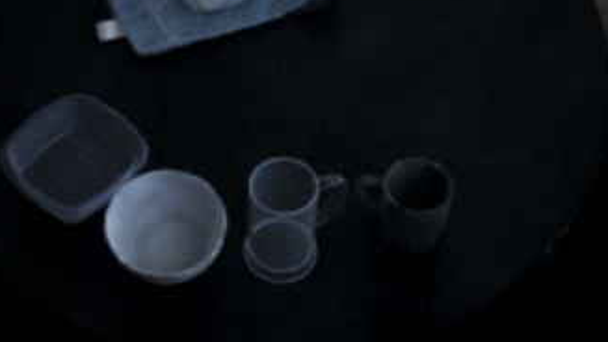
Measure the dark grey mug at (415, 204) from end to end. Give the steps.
Physical size ≈ 11.4 cm
Edge pixels: (390, 166), (438, 238)
Size in the image = √((438 − 390)² + (238 − 166)²) = 87 px
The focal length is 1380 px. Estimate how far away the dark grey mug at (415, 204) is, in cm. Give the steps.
Depth = focal length × physical size ÷ size in the image = 1380 × 11.4 ÷ 87 = 180.8 cm
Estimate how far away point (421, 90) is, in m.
1.994
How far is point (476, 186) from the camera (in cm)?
188.4
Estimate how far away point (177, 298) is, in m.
1.795
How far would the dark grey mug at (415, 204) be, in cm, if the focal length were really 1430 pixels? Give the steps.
Depth = focal length × physical size ÷ size in the image = 1430 × 11.4 ÷ 87 = 187.4 cm
